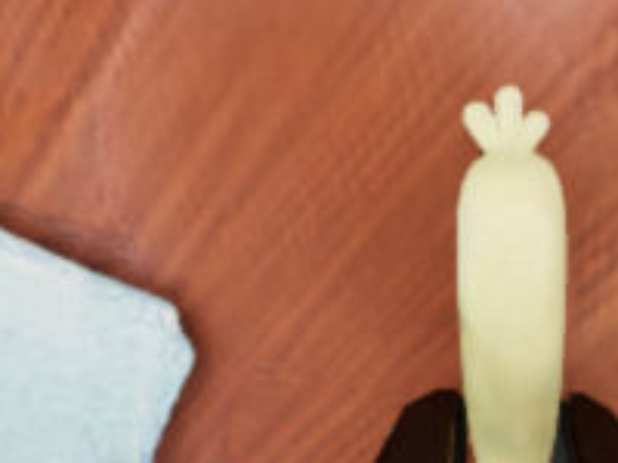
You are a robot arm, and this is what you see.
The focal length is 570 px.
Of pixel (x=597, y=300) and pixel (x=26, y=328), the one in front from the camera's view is pixel (x=597, y=300).
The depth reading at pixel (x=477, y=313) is one hundred millimetres.
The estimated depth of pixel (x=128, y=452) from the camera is one hundred seventy-two millimetres.
